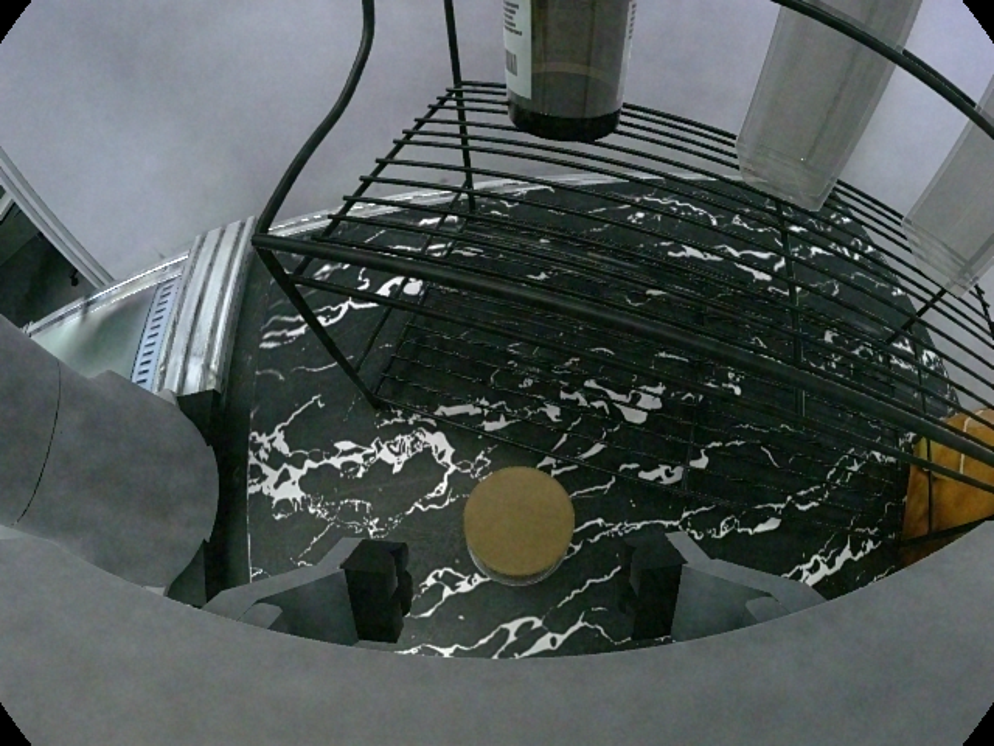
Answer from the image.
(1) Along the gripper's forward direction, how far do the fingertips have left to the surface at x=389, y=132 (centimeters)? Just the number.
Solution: 27.4
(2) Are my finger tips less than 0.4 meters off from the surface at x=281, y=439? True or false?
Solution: True.
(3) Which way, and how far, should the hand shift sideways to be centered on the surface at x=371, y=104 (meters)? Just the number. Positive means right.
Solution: -0.131
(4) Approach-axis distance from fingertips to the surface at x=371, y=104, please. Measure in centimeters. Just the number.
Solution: 24.2
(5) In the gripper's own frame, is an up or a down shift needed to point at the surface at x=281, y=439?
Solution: down
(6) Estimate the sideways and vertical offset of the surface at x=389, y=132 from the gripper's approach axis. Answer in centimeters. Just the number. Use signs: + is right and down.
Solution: [-12.1, -26.8]
